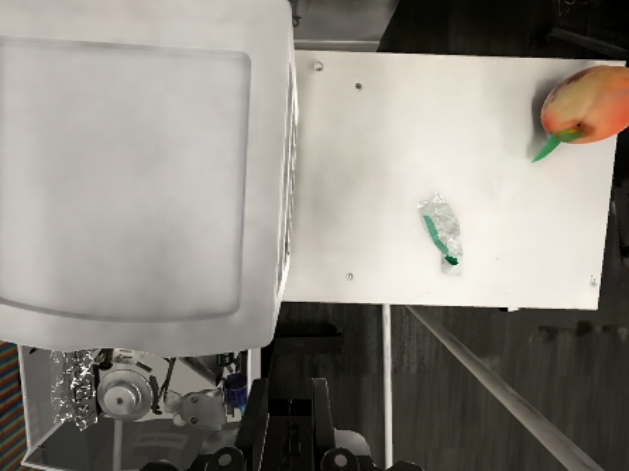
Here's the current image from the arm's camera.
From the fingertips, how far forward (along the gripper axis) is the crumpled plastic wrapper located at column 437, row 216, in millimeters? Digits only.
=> 191
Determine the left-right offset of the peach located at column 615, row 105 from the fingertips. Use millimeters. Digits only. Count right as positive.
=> +292
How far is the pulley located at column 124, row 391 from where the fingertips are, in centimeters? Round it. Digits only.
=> 16
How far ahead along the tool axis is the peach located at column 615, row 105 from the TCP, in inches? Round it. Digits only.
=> 5
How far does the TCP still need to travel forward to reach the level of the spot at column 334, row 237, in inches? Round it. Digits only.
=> 8
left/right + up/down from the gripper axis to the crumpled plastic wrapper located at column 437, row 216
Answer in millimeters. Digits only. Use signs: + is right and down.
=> +160, -73
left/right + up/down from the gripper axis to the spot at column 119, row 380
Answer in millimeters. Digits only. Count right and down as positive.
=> -137, +46
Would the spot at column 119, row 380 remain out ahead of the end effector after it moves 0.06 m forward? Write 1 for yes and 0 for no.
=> 1
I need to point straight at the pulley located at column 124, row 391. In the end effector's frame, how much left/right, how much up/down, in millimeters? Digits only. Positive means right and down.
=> -130, +51
